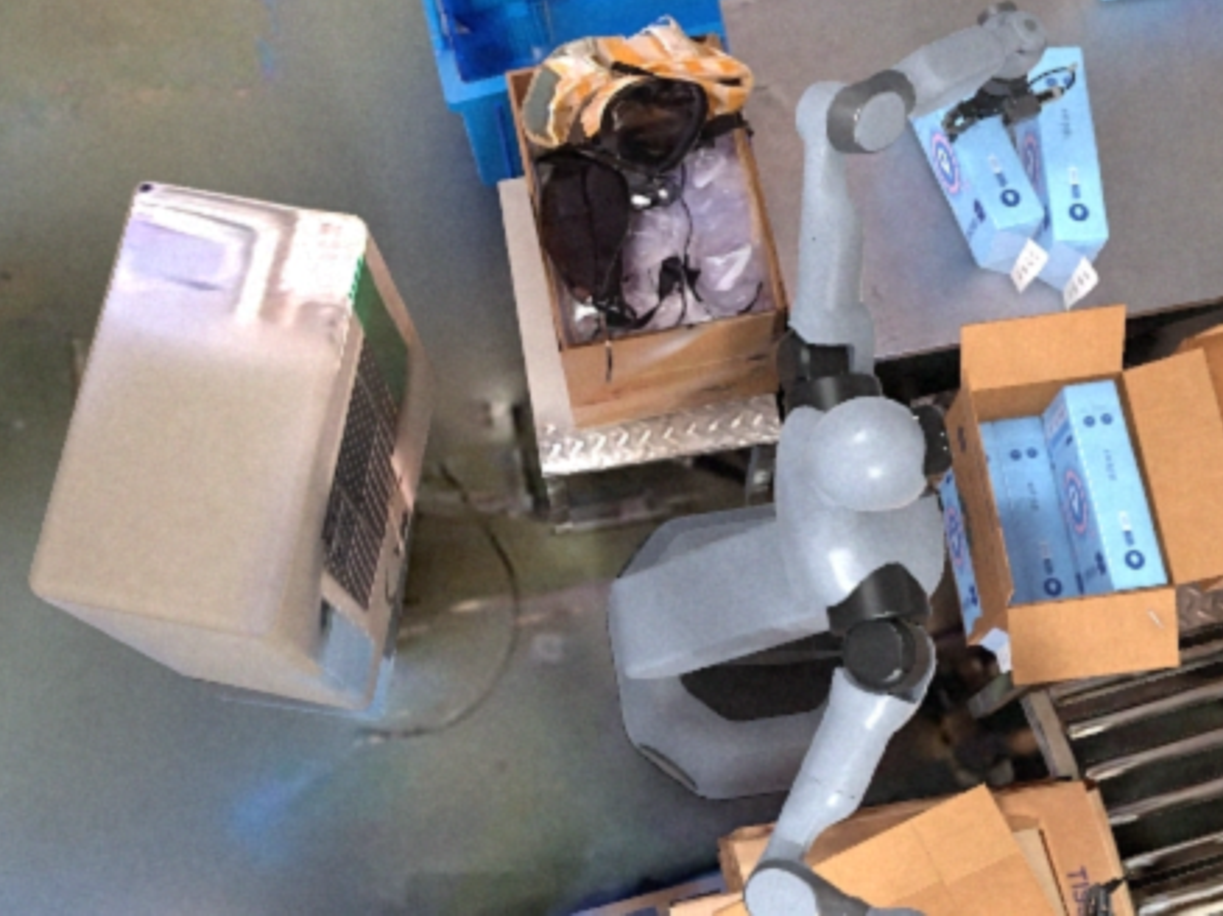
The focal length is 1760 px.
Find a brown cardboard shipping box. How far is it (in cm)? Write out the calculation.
Location: (1065, 353)
Edges: (1079, 310), (1122, 672)
Span in the image = sqrt((1122 - 1079)^2 + (672 - 310)^2) = 365 px
Real span: about 56.6 cm
Distance from the camera = focal length * real span / span in the image = 1760 * 56.6 / 365 = 272.9 cm
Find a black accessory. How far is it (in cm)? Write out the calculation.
Location: (590, 233)
Edges: (544, 248), (684, 78)
Span in the image = sqrt((684 - 544)^2 + (248 - 78)^2) = 220 px
Real span: about 35.6 cm
Distance from the camera = focal length * real span / span in the image = 1760 * 35.6 / 220 = 284.8 cm
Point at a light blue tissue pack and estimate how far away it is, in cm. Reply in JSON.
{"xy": [1034, 512], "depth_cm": 293.5}
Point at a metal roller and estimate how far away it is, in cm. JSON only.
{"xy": [1199, 693], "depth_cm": 297.7}
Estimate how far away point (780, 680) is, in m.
3.234
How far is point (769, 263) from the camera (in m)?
2.900
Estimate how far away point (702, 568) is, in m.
2.901
